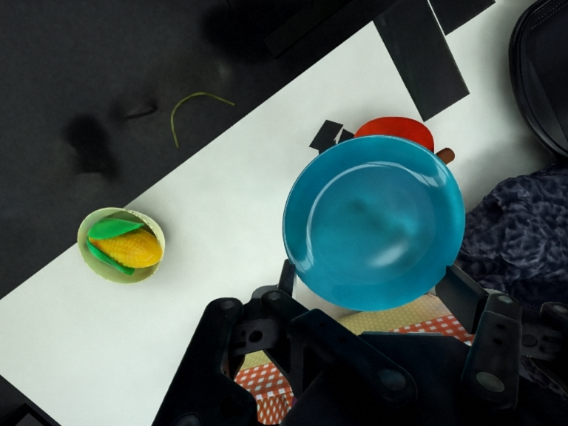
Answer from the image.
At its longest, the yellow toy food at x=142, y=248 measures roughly 8 centimeters.
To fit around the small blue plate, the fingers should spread 10 centimeters.
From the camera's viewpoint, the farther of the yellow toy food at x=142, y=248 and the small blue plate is the yellow toy food.
